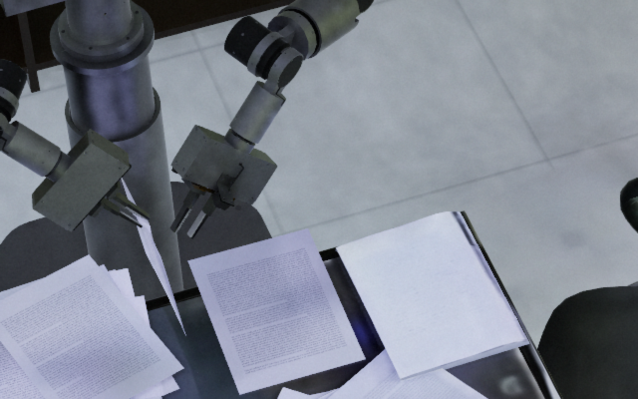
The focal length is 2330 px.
the white printed sheet located at (158, 263) camera distance (cm): 368
point (421, 314) depth (cm): 374
point-to-point distance point (48, 201)–the white printed sheet located at (158, 263) (cm): 24
point-to-point distance point (253, 177)–point (364, 379) (cm): 39
point (253, 177) distance from viewpoint (cm): 353
point (48, 201) depth (from camera) (cm): 353
measured depth of point (439, 232) (cm): 386
point (3, 392) ↔ point (354, 353) distance (cm): 56
